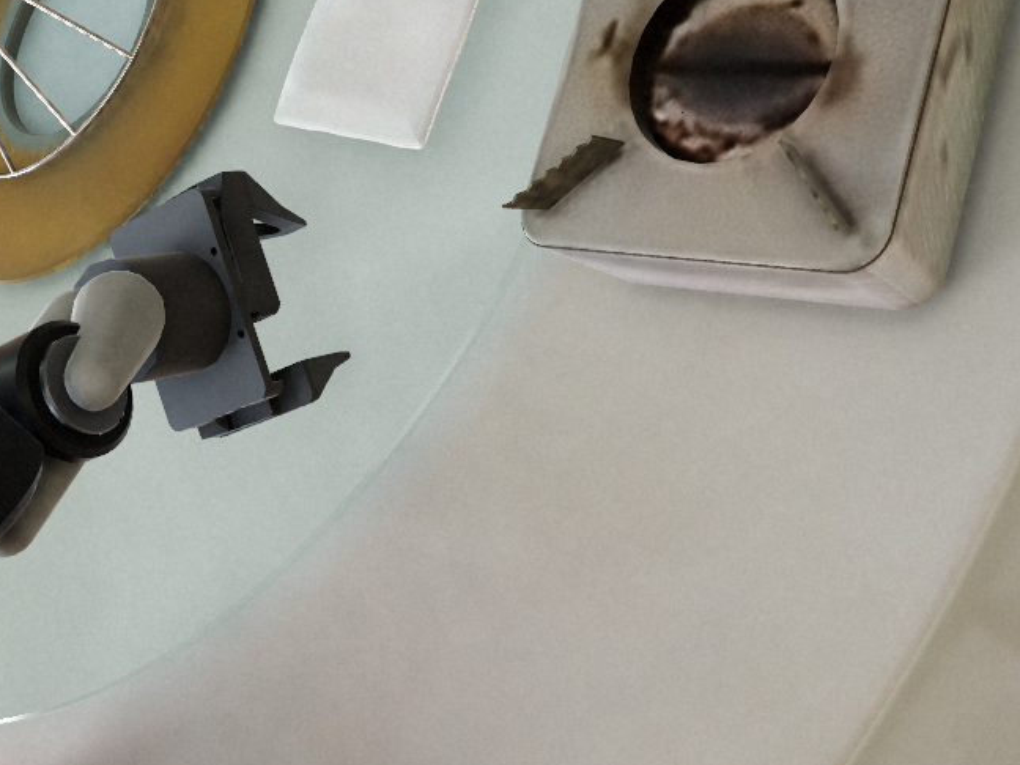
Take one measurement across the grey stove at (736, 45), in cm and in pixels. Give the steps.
Real size ≈ 18.0 cm
Edges: (578, 7), (986, 105)
Size in the image = sqrt((986 - 578)^2 + (105 - 7)^2) = 420 px
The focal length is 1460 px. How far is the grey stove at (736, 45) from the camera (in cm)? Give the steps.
Depth = focal length * real size / size in the image = 1460 * 18.0 / 420 = 62.6 cm
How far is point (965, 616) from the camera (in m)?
0.569
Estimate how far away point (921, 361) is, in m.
0.586
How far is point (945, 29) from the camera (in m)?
0.543
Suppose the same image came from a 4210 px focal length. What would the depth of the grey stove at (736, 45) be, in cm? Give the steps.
Depth = focal length * real size / size in the image = 4210 * 18.0 / 420 = 180.4 cm
